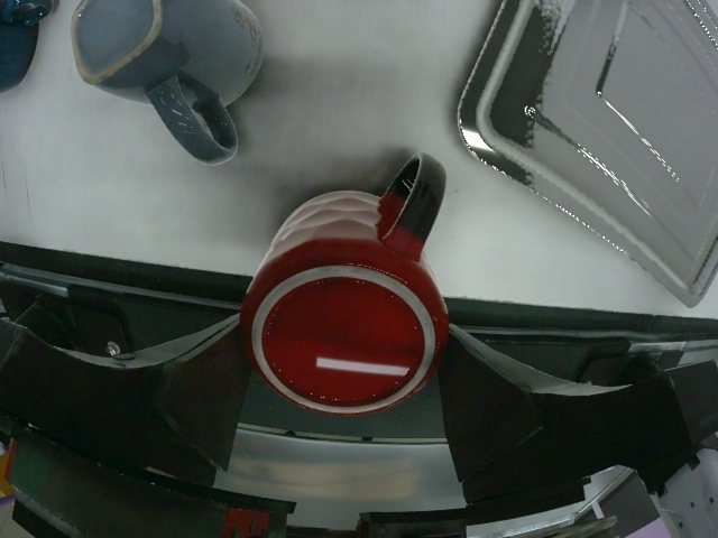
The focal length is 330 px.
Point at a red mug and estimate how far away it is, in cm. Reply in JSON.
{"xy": [327, 332], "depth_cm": 11.8}
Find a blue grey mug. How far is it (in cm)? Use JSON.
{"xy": [125, 44], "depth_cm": 7.0}
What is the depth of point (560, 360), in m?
0.249
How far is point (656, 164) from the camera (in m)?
0.170
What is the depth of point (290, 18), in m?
0.139
